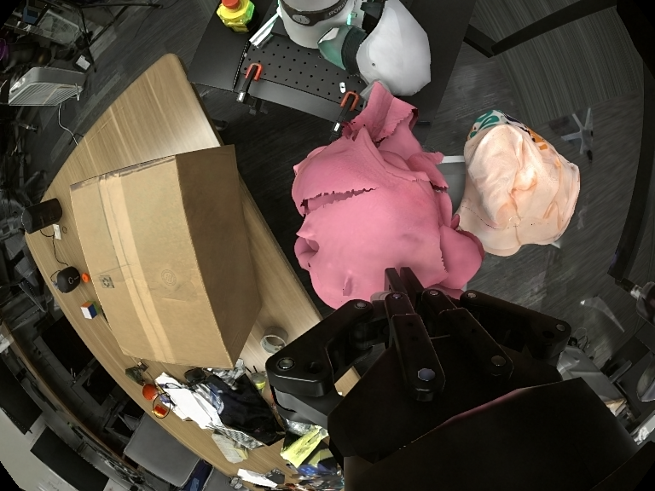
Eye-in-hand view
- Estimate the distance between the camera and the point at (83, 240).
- Approximately 0.443 m.
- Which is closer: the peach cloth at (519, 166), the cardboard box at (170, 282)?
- The peach cloth.
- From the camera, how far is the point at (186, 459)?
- Approximately 1.132 m.
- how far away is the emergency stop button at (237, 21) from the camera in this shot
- Approximately 0.423 m.
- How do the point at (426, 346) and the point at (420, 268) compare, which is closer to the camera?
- The point at (426, 346).
